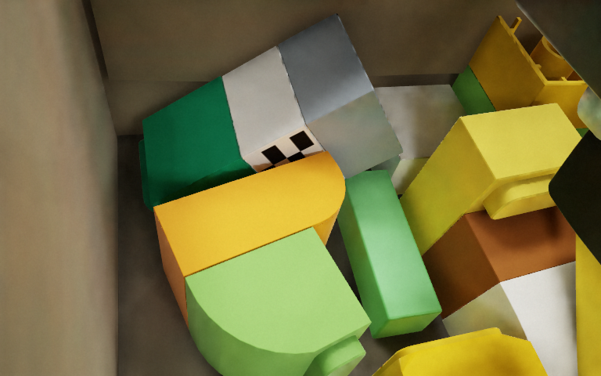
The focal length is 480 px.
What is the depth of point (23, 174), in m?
0.064
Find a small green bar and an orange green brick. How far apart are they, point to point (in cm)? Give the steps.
Small green bar: pixel (400, 292), depth ≈ 12.6 cm
Orange green brick: pixel (277, 314), depth ≈ 9.9 cm
Difference in the image plane ≈ 3.1 cm
Depth difference = 12.6 - 9.9 = 2.7 cm
Straight-line distance = sqrt(difference in the image plane^2 + depth difference^2) = sqrt(3.1^2 + 2.7^2) = 4.1 cm
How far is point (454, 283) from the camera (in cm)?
13.2
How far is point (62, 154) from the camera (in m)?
0.086
